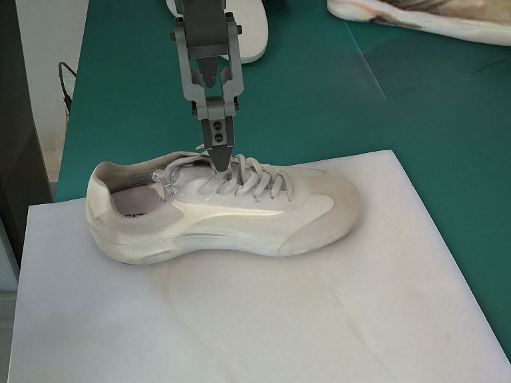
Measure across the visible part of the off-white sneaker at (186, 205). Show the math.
Physical size ≈ 23.6 cm
Edges: (85, 212), (361, 195)
Apparent size = sqrt((361 - 85)^2 + (212 - 195)^2) = 277 px
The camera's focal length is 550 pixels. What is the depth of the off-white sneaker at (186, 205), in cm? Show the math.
Depth = focal length * physical size / apparent size = 550 * 23.6 / 277 = 46.9 cm
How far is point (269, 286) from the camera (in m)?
0.463
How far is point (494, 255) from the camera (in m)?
0.486
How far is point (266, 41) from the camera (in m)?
0.694
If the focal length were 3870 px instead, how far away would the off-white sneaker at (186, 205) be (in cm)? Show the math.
Depth = focal length * physical size / apparent size = 3870 * 23.6 / 277 = 329.7 cm
